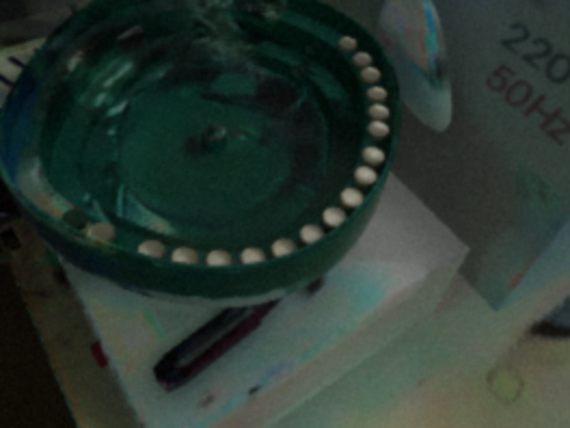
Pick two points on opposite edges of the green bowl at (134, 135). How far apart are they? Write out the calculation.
Physical size ≈ 27.3 cm
Edges: (17, 75), (379, 196)
Size in the image = sqrt((379 - 17)^2 + (196 - 75)^2) = 382 px
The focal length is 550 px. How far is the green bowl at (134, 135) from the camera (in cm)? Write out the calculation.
Depth = focal length * physical size / size in the image = 550 * 27.3 / 382 = 39.3 cm
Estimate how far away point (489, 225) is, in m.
0.502
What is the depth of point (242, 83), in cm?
47.2
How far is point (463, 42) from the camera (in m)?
0.442
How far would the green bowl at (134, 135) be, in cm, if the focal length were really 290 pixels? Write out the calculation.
Depth = focal length * physical size / size in the image = 290 * 27.3 / 382 = 20.7 cm
